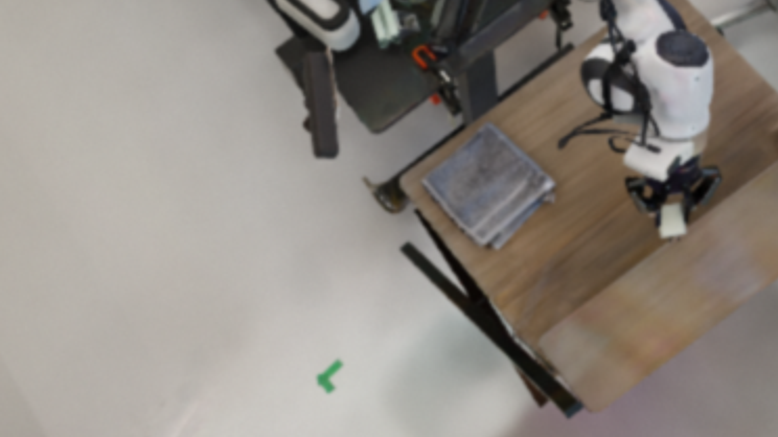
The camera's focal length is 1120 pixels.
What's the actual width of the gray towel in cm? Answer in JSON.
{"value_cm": 18}
